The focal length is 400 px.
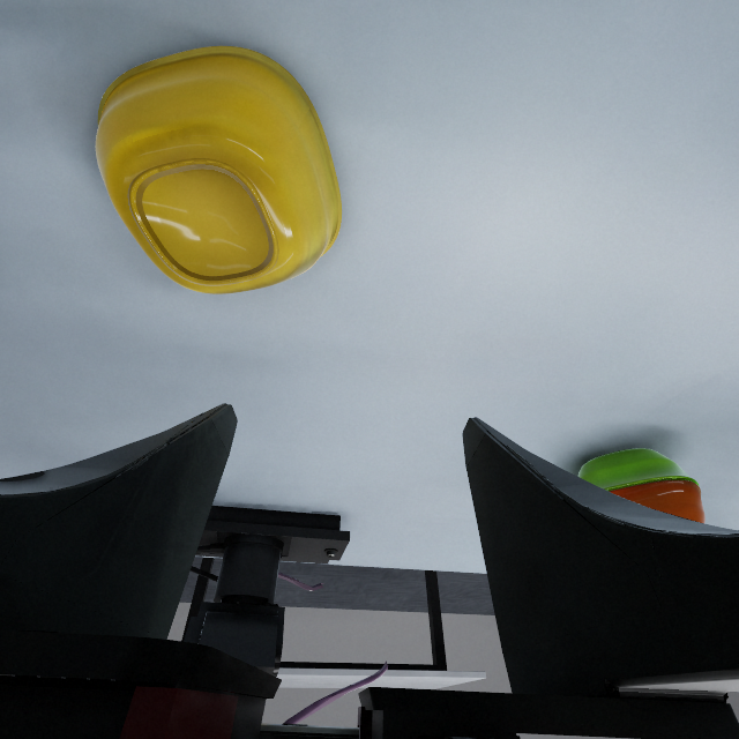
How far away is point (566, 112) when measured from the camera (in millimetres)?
163

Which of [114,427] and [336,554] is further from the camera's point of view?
[336,554]

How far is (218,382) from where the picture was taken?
28.9 centimetres

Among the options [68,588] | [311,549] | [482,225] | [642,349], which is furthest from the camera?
[311,549]

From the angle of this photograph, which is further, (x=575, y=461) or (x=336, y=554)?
(x=336, y=554)

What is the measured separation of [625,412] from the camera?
1.047 ft

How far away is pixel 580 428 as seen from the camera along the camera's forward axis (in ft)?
1.103

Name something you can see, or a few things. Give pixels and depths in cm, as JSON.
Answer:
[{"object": "small yellow dish", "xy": [213, 214], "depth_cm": 15.3}]

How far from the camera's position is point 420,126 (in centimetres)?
16.6

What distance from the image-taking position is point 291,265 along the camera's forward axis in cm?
17.2

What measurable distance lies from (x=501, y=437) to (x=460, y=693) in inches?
2.78

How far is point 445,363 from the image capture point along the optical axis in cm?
27.5

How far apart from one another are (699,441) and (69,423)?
1.747ft

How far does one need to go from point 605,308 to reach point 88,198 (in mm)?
280

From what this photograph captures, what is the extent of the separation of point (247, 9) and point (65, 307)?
190mm

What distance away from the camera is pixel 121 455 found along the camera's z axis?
3.59 inches

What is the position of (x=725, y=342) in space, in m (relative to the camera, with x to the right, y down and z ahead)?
(0.231, -0.018, 0.261)

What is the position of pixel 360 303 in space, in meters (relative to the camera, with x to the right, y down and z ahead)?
(-0.005, -0.039, 0.235)
